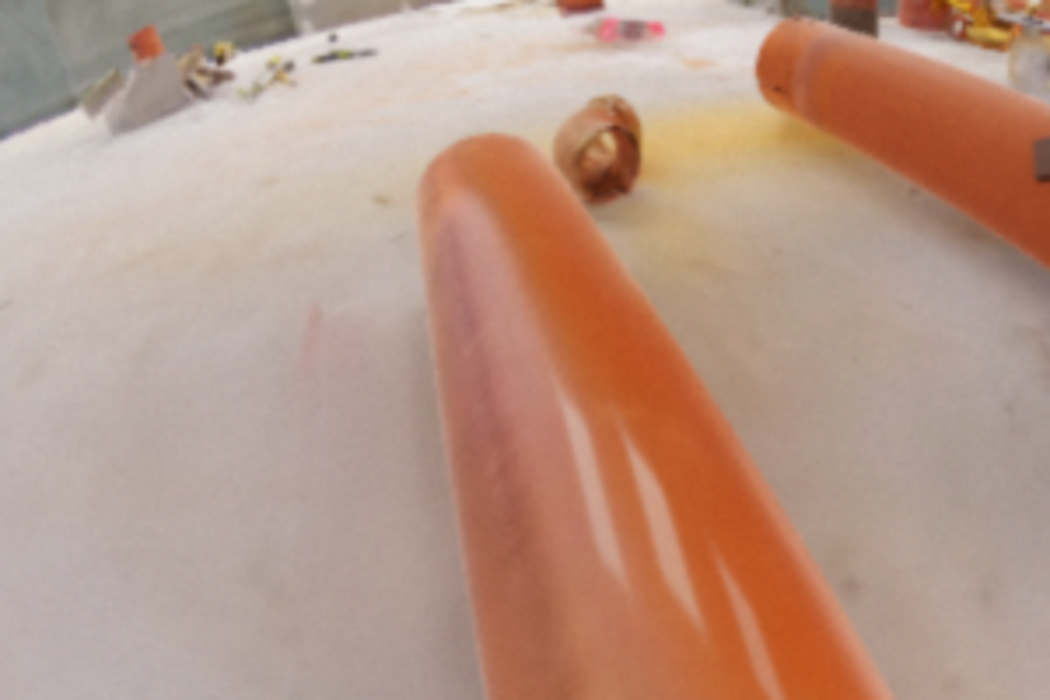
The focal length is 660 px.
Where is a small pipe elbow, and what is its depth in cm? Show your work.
Position in the image: (603, 173)
Edge pixels: (576, 112), (631, 188)
Size in pixels = √((631 - 576)² + (188 - 112)²) = 94 px
Physical size ≈ 8.6 cm
Depth = focal length · physical size / size in pixels = 660 · 8.6 / 94 = 60.4 cm
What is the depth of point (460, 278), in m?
0.295
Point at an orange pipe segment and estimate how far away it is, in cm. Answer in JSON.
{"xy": [929, 141], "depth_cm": 41.4}
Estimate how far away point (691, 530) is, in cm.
15.3
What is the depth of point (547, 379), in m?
0.212
